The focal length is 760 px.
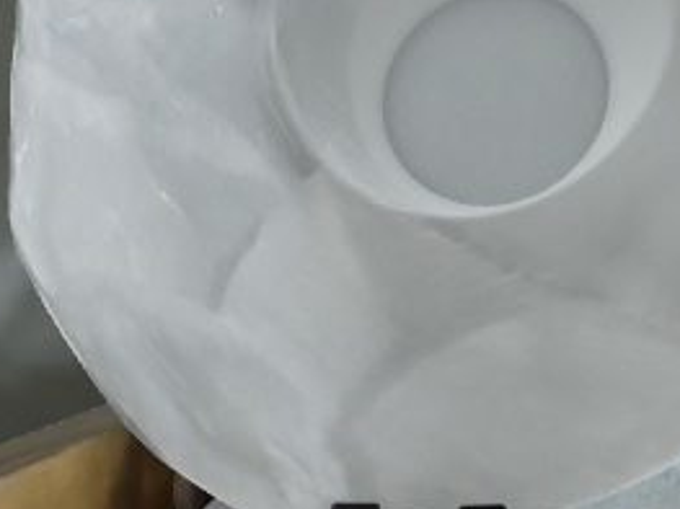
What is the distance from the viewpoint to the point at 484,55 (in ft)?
1.399

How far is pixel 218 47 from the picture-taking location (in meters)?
0.207

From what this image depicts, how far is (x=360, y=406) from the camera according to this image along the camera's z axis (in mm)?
162

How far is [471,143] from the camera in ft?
1.419

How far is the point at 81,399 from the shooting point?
38.8cm

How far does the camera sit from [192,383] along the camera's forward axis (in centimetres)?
15.9

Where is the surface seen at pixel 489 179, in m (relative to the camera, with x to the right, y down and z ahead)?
(0.086, -0.043, 0.432)

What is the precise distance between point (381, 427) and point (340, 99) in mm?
212

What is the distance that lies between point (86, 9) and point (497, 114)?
29.9 centimetres

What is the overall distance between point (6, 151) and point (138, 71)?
17.0cm

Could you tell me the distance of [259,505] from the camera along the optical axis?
5.67 inches

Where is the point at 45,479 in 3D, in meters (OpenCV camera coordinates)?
(-0.085, 0.066, 0.203)

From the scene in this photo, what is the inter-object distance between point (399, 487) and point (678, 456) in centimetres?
5.4

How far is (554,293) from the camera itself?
0.179m
